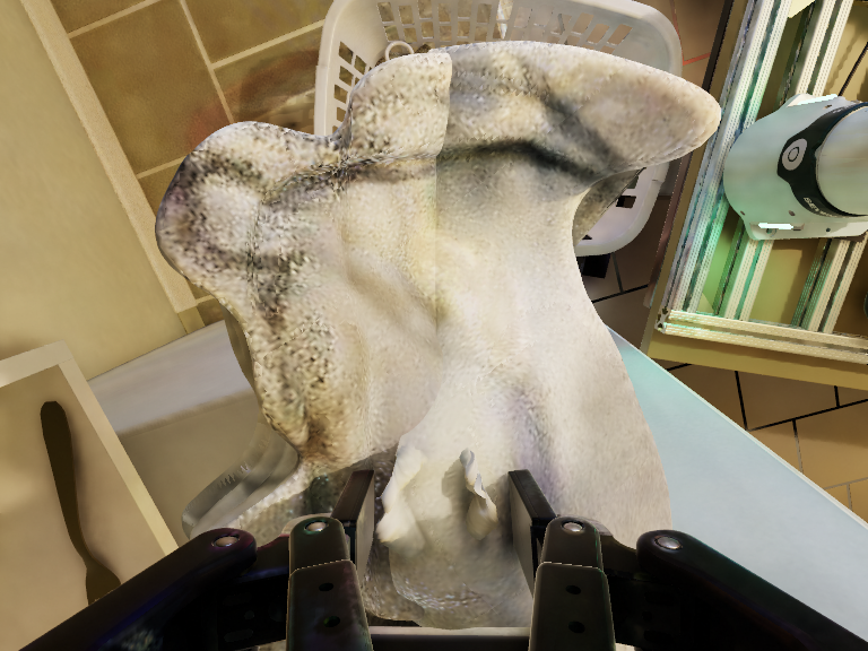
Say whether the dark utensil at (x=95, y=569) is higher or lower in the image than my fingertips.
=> lower
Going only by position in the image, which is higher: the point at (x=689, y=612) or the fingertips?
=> the fingertips
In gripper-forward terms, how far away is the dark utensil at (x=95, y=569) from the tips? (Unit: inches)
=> 6 in
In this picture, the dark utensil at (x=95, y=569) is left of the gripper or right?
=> left
